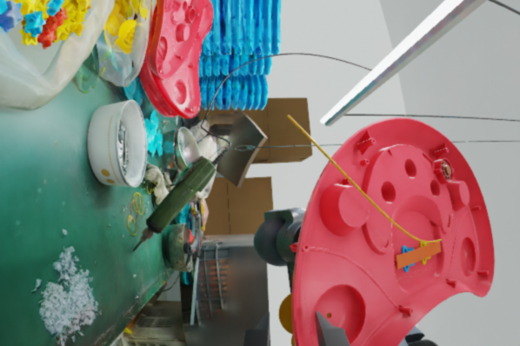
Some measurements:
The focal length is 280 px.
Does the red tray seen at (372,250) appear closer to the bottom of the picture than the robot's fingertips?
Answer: no
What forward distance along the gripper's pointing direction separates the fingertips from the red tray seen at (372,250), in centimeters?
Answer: 5.4 cm
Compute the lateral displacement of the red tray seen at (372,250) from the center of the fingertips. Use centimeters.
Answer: right 7.2 cm
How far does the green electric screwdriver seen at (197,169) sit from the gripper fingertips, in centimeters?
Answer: 41.4 cm
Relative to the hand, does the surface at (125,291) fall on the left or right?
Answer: left
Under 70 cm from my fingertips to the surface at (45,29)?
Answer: yes
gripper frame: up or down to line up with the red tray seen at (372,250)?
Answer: up
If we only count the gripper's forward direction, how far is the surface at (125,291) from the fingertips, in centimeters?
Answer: 25.4 cm
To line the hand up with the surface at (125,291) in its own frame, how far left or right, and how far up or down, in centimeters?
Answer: left 29.0 cm, down 14.4 cm
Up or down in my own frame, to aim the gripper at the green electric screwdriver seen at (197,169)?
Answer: up
